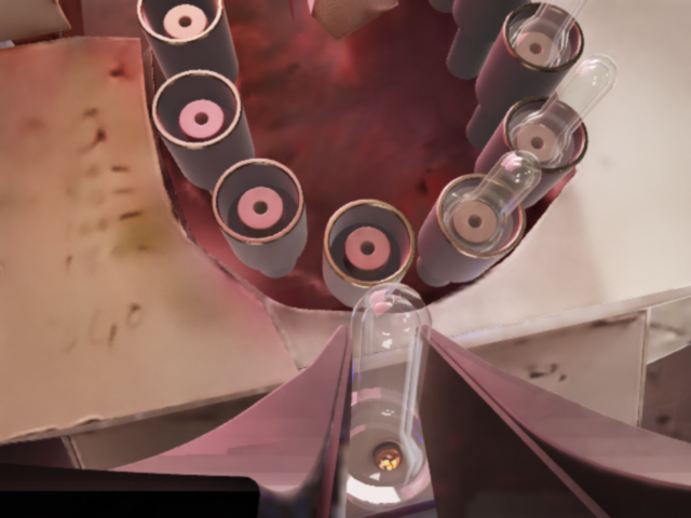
> For my depth test, please say which of the point at (477, 56) and the point at (51, 147) is the farther object.
a) the point at (51, 147) b) the point at (477, 56)
b
> Tell me if the point at (299, 159) is beyond 20 cm from the camera.
a) Yes b) No
a
> What's the straight distance from the point at (477, 56) over to the holder cup at (260, 221)?
a) 9.4 cm b) 18.4 cm
b
